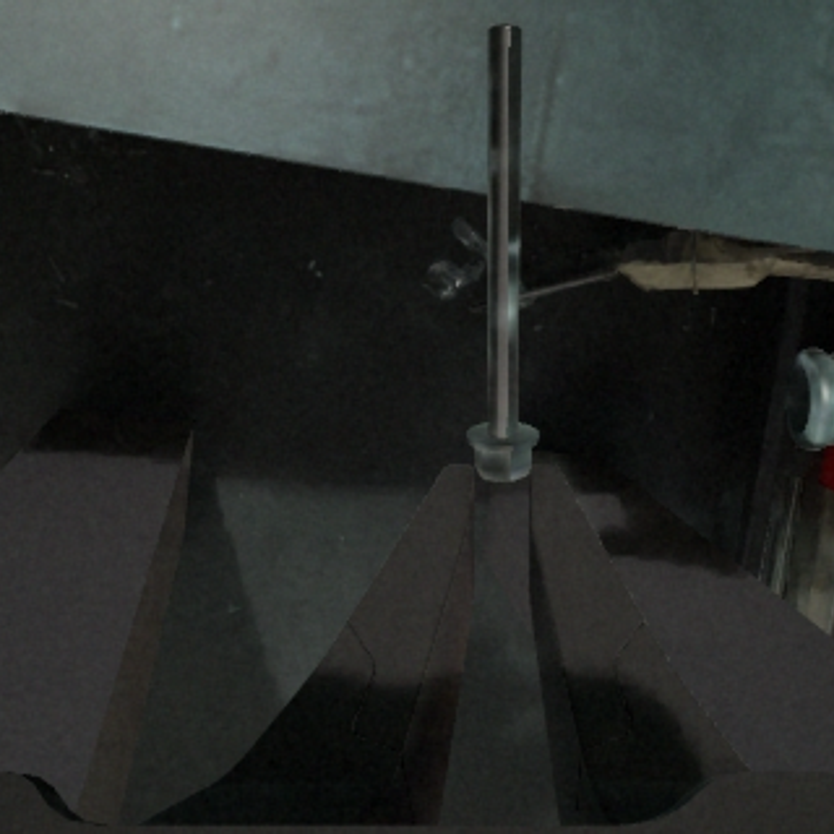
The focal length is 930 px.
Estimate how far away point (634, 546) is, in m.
0.86
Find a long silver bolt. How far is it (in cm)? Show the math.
Location: (493, 441)
Endpoints: (503, 24), (503, 482)
Span in the image = 482 - 24 = 458 px
True span ≈ 6.0 cm
Distance from the camera = focal length * true span / span in the image = 930 * 6.0 / 458 = 12.2 cm
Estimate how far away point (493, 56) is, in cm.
11.6
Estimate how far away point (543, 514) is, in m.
0.12
